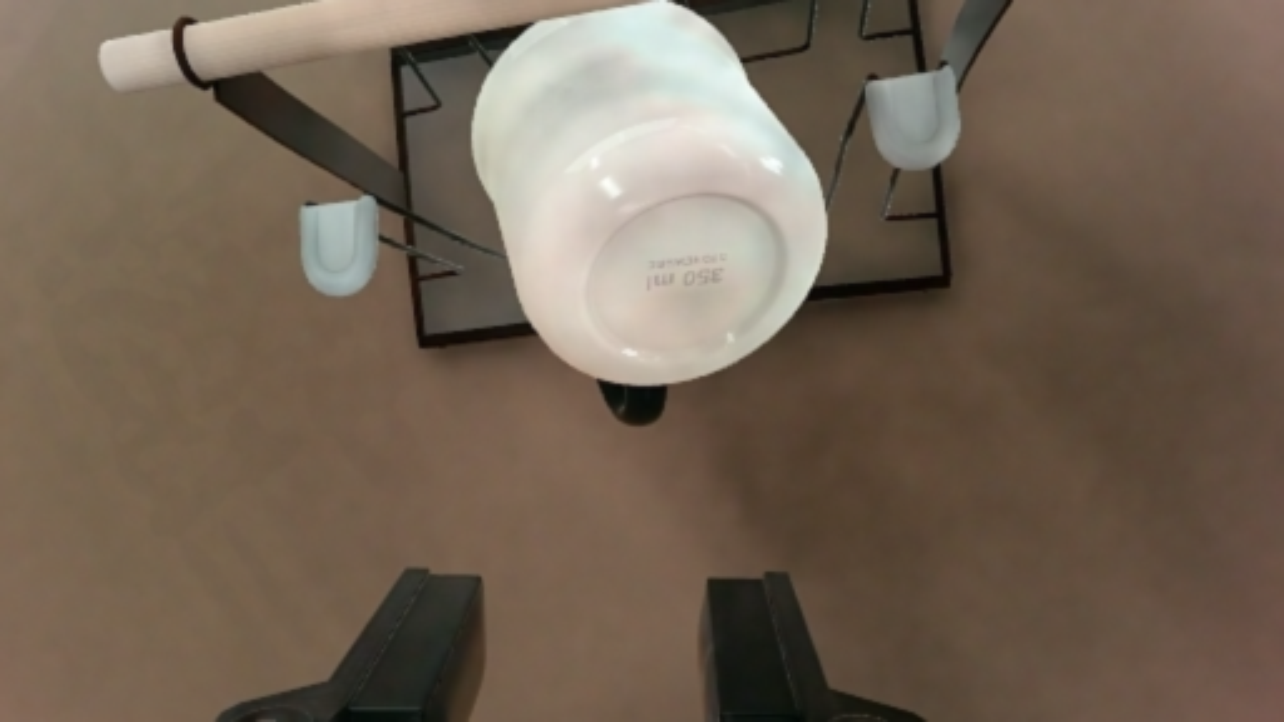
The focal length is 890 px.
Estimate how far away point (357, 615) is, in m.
0.395
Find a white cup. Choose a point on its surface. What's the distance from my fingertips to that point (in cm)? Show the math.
Where the fingertips would meet: pixel (596, 614), depth ≈ 17.0 cm
White cup: pixel (623, 199), depth ≈ 21.8 cm
Ahead = object depth - fingertip depth = 21.8 - 17.0 = 4.8 cm
Right of the fingertips ≈ 0.4 cm
Down from the fingertips ≈ -8.8 cm
Total distance = sqrt(ahead^2 + right^2 + down^2) = sqrt(4.8^2 + 0.4^2 + (-8.8)^2) = 10.0 cm
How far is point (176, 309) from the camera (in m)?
0.418
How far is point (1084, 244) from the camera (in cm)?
36.2
